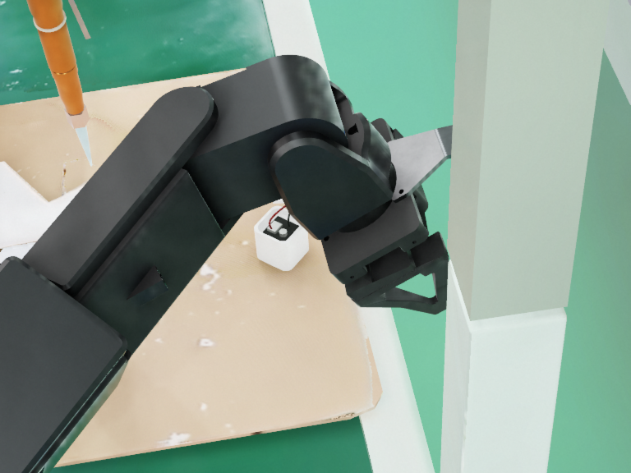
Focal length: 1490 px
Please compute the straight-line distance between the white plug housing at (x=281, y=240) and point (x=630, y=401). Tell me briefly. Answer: Just about 277 millimetres.
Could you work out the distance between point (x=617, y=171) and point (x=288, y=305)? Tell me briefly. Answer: Estimated: 299 millimetres.
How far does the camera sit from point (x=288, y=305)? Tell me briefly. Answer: Estimated at 1090 millimetres.
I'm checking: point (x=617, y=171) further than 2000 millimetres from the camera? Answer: nope
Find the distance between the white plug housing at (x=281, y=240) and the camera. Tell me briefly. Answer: Depth: 1100 millimetres.
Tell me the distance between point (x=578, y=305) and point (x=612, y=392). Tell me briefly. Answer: Just about 83 millimetres.
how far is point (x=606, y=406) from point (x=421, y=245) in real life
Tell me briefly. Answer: I'd say 204 millimetres.
